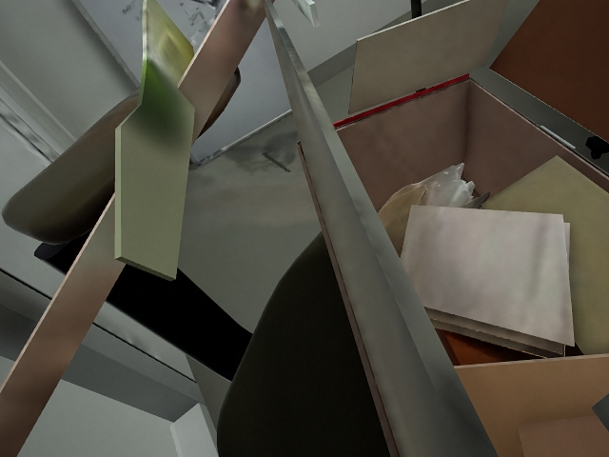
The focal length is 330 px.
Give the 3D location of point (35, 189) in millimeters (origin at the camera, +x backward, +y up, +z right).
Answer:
(-256, 28, -194)

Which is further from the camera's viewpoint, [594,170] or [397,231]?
[397,231]

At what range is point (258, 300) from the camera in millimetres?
979

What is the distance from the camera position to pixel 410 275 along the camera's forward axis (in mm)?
210

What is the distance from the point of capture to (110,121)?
295 millimetres

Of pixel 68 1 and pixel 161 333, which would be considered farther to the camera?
pixel 68 1

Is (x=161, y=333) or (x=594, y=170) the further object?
(x=161, y=333)

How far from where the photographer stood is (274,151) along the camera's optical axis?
1.487 metres

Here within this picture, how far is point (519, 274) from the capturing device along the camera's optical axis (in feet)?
0.558

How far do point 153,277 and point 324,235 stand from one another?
17.8cm

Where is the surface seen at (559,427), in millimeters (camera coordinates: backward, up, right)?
(-93, -59, 75)

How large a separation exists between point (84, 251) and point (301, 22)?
5.510 feet

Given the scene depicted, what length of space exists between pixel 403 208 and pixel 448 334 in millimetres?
122

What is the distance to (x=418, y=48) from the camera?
272mm

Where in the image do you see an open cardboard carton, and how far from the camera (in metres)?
[487,158], 0.315 metres

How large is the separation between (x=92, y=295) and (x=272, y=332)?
6.32 inches

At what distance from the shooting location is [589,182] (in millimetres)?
184

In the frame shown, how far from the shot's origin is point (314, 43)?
166.0 centimetres
